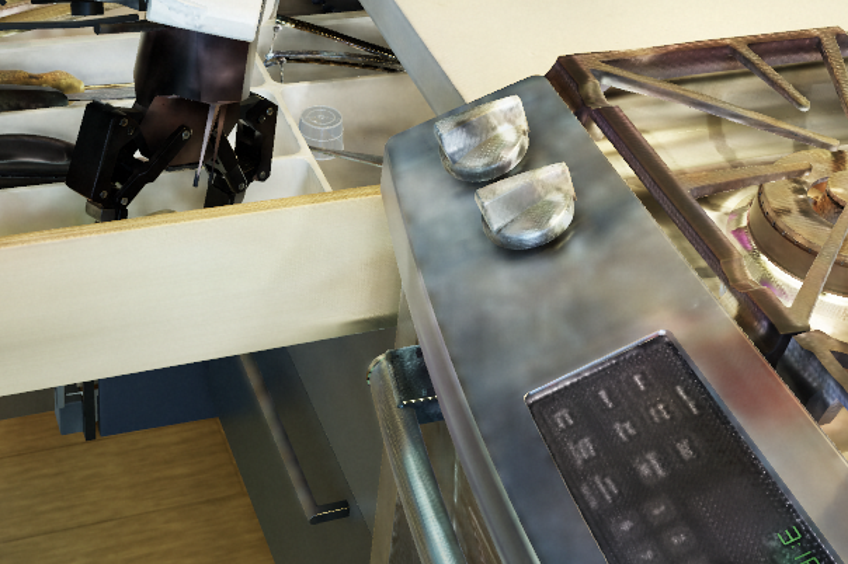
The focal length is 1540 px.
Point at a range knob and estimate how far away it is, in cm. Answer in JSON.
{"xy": [497, 145], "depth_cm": 88.9}
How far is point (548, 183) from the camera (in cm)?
84.2
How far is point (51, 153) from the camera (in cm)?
110.3
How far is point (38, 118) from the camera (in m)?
1.097
